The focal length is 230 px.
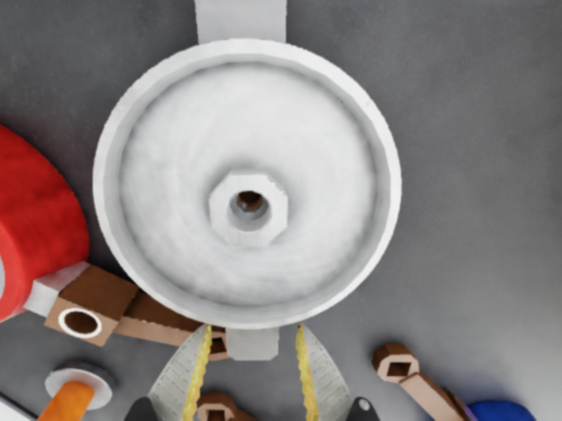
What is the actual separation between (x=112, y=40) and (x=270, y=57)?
0.308 feet

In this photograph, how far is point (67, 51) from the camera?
0.333 feet

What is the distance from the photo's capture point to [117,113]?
68 millimetres

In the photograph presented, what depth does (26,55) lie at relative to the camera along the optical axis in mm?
100

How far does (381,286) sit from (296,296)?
0.300 ft

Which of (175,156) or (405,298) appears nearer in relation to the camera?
(175,156)

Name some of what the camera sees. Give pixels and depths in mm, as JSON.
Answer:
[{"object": "lid", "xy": [206, 121], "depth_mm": 84}, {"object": "handle", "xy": [417, 385], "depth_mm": 201}]

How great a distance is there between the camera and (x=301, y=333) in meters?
0.118

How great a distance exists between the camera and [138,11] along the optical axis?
10.1cm

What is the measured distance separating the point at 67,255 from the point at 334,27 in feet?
0.646

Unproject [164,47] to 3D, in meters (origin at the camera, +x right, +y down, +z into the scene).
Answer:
(-0.059, -0.081, 0.107)

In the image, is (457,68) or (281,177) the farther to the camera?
(457,68)

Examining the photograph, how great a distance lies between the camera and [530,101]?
0.460 ft

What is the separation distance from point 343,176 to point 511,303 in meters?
0.200

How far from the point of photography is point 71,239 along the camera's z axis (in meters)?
0.125

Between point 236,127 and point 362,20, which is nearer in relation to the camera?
point 236,127

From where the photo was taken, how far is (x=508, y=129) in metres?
0.145

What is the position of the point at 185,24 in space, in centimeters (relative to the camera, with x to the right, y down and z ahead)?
(-4.7, -9.0, 10.5)
